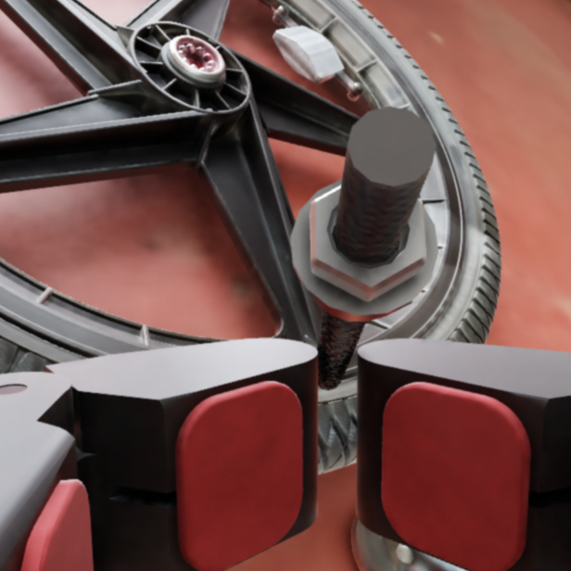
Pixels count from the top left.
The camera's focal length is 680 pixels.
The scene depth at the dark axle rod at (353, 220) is 7.6 centimetres.
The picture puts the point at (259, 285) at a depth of 37.3 centimetres.
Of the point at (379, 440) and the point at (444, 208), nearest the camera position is the point at (379, 440).
